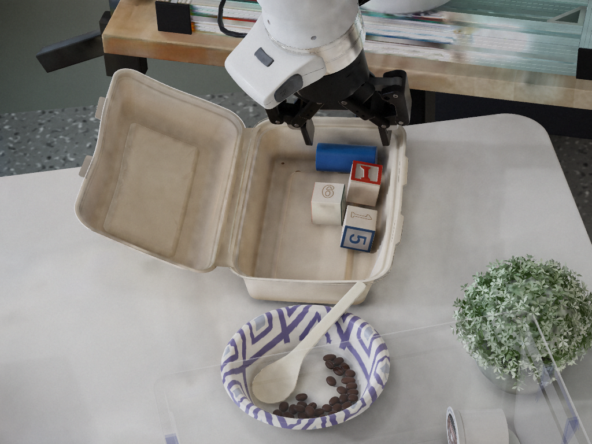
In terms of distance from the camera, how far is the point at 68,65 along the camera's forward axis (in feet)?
7.11

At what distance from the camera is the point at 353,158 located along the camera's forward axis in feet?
6.14

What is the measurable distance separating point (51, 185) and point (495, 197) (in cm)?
45.1

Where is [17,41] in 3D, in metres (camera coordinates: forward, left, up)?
(3.307, 0.495, 0.320)

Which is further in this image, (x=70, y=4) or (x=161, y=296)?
(x=70, y=4)

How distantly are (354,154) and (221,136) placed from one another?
13.8cm

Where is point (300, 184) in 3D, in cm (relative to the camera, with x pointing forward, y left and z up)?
(187.5, -0.4, 3.8)

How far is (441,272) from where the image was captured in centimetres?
178.4

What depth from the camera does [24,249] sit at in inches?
72.04

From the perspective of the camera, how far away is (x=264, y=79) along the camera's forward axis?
1.68m

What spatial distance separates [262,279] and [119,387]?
16.4 centimetres

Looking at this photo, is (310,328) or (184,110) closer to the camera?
(310,328)

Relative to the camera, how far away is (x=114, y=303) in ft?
5.81

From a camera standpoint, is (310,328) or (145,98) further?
(145,98)

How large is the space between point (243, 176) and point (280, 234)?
0.223 feet

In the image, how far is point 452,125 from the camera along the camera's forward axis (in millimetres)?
1946

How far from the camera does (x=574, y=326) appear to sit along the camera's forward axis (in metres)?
1.60
